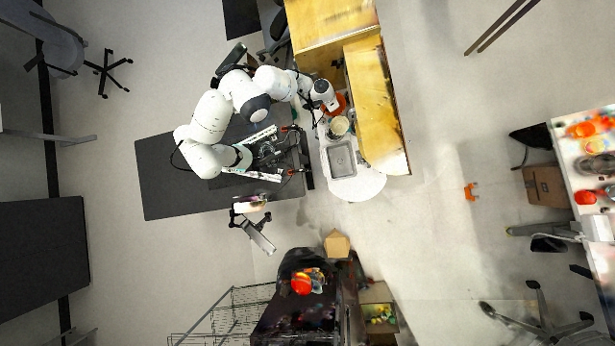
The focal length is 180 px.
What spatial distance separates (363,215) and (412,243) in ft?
1.620

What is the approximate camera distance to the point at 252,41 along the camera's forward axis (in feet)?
6.440

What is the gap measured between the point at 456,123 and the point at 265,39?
69.49 inches

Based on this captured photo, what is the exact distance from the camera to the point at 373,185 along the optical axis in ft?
3.842

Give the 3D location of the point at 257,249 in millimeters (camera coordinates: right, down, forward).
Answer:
(-551, 834, 1941)

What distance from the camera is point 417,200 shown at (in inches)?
64.31

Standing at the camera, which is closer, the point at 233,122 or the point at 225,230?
the point at 233,122

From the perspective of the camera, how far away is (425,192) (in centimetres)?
162.1

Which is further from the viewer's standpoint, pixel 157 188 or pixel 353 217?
pixel 353 217

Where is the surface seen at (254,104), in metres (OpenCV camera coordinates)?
(-0.173, -0.222, 0.576)

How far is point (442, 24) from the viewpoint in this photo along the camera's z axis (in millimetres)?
1600

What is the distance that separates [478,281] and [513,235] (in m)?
0.482

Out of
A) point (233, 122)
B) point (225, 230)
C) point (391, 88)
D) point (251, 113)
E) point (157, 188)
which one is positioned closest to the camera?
point (251, 113)

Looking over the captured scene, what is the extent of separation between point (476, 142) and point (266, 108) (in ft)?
6.102

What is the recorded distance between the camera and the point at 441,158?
1597 millimetres

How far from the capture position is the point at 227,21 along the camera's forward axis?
6.642 ft

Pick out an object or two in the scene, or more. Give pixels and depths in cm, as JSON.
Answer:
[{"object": "tan box", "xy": [339, 241], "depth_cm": 159.4}, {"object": "white pot", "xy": [336, 125], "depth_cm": 119.7}, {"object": "open carton", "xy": [373, 294], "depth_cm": 153.4}, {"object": "sink", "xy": [336, 160], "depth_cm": 128.4}]

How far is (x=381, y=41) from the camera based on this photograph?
0.782 meters
